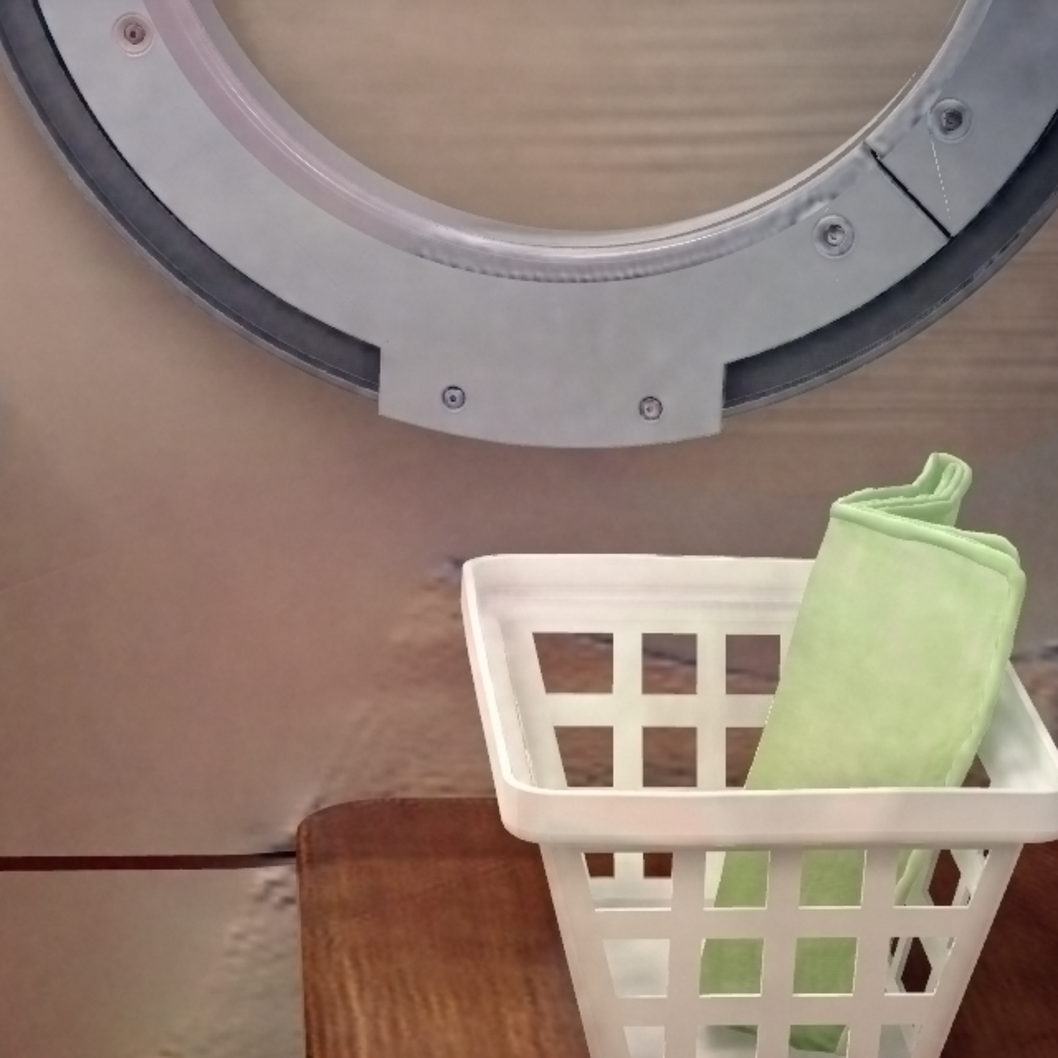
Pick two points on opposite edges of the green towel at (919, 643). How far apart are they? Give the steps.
Real size ≈ 3.8 cm
Endpoints: (800, 607), (1005, 670)
Apparent size = √((1005 − 800)² + (670 − 607)²) = 214 px
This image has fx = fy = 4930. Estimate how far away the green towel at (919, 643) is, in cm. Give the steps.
Depth = focal length × real size ÷ apparent size = 4930 × 3.8 ÷ 214 = 87.5 cm
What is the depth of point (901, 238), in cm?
95.3
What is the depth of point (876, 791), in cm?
84.4
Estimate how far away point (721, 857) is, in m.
0.982
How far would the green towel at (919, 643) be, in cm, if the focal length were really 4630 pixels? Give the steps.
Depth = focal length × real size ÷ apparent size = 4630 × 3.8 ÷ 214 = 82.2 cm
